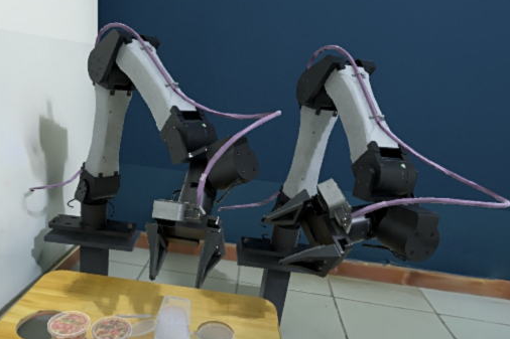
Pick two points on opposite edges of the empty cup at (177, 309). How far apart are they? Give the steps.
Physical span ≈ 4.4 cm
Endpoints: (160, 307), (190, 312)
Span in the image = √((190 − 160)² + (312 − 307)²) = 30 px
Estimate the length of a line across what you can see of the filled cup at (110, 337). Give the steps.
Physical span ≈ 4.7 cm
Endpoints: (91, 337), (129, 337)
Span in the image = 129 − 91 = 38 px
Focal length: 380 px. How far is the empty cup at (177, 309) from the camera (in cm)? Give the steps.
Distance = focal length × physical span / span in the image = 380 × 4.4 / 30 = 55.7 cm
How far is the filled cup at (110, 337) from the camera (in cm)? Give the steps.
Distance = focal length × physical span / span in the image = 380 × 4.7 / 38 = 47.0 cm
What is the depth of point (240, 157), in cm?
55.8
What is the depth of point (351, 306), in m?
1.139
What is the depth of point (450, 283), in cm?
126.9
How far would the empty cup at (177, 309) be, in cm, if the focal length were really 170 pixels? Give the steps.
Distance = focal length × physical span / span in the image = 170 × 4.4 / 30 = 24.9 cm
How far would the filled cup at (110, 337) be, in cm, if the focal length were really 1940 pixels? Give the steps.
Distance = focal length × physical span / span in the image = 1940 × 4.7 / 38 = 239.9 cm
